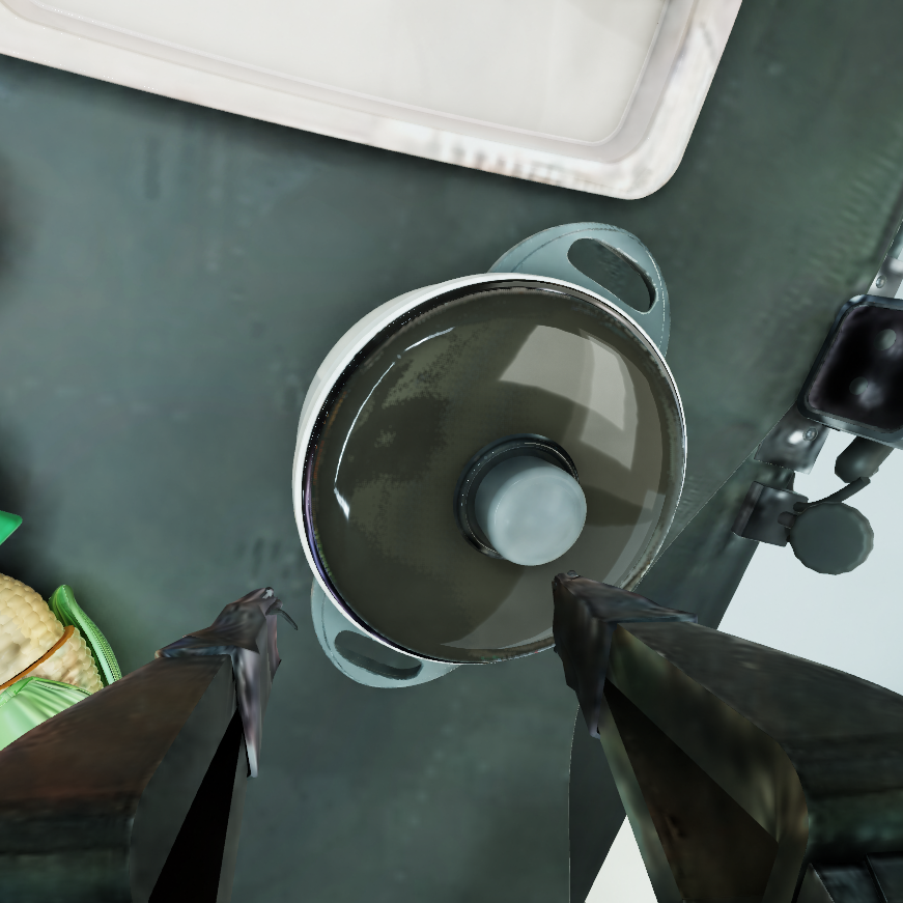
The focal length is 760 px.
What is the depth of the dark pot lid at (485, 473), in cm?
20.4
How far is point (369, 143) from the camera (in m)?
0.220
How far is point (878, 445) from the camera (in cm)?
27.8
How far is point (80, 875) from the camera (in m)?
0.067
